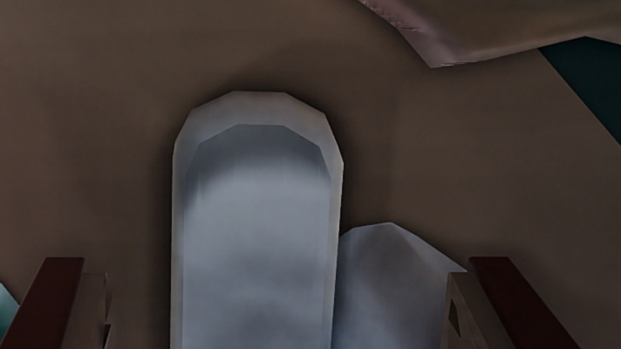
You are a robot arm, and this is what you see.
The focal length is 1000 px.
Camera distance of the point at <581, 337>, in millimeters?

Its depth is about 130 mm.

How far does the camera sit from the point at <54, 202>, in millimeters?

The point at <54, 202> sits about 118 mm away.

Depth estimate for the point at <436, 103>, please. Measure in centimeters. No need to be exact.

Roughly 12 cm from the viewpoint.

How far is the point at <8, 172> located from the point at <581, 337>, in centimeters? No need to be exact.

Estimated: 7 cm.

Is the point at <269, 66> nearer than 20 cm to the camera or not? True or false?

true

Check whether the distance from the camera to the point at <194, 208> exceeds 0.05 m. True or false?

true

